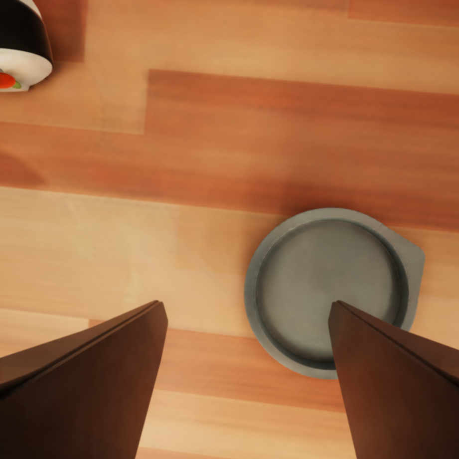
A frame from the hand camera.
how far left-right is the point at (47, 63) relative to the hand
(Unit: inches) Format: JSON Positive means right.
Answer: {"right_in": -3.3}
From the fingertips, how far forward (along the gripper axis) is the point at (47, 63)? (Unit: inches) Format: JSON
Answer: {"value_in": 3.7}
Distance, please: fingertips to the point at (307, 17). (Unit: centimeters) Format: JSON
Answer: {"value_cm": 13.2}
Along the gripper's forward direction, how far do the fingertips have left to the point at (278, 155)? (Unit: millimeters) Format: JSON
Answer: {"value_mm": 79}
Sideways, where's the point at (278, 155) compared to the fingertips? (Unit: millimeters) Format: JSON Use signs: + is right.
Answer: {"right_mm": 13}
